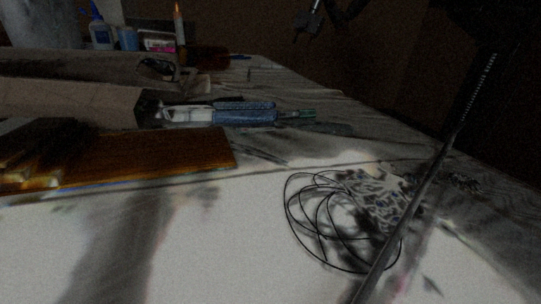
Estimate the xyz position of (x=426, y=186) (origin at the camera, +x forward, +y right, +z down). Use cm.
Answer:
(23.7, 15.8, 3.5)

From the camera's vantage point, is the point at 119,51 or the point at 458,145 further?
the point at 458,145

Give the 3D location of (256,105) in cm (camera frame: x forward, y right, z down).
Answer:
(40.6, -2.5, -8.1)

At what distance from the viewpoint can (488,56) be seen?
1.00 metres

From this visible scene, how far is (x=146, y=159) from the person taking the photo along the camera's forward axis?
10.38 inches

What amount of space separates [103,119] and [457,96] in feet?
4.50

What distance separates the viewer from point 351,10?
1.29 meters

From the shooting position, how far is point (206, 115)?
369mm

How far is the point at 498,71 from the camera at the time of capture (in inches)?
36.92

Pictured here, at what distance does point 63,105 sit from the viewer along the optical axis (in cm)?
29.2

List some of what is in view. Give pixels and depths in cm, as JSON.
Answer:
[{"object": "long thin metal rod", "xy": [401, 226], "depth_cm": 18.5}, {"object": "blue handled pliers", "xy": [232, 113], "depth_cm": 37.6}, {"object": "jewellery", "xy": [362, 187], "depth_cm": 25.1}, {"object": "flat orange-brown rectangular slab", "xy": [196, 155], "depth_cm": 28.1}]

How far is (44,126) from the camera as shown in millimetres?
251

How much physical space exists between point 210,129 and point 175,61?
15.0 centimetres

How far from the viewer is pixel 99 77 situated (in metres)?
0.32

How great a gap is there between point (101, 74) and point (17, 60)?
0.311 ft

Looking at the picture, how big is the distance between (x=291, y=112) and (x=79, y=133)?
29.9 centimetres

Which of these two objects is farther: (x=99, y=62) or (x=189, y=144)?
(x=99, y=62)

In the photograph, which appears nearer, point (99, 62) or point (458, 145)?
point (99, 62)
